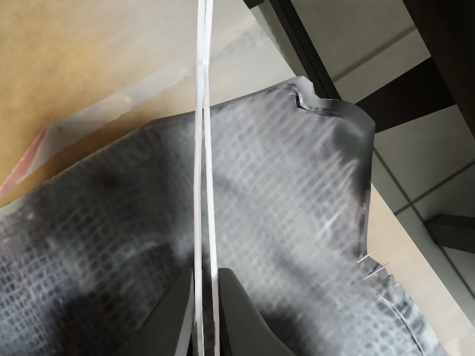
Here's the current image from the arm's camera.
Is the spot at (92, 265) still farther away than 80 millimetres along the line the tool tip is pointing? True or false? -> false
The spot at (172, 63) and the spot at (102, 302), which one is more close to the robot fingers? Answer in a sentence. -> Of the spot at (172, 63) and the spot at (102, 302), the manipulator's fingertips sit nearer to the spot at (102, 302).
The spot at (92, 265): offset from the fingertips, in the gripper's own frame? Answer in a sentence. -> The fingertips will meet the spot at (92, 265) after a gripper-frame move of 37 millimetres left, 19 millimetres down and 32 millimetres forward.
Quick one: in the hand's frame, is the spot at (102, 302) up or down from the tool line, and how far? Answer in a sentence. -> In the gripper frame, the vertical correction needed to align with the spot at (102, 302) is 28 millimetres down.
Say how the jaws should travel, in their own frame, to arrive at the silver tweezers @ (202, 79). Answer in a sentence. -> The TCP reaches the silver tweezers @ (202, 79) after a tool-frame translation of 1 millimetre to the left, 44 millimetres up and 26 millimetres forward.
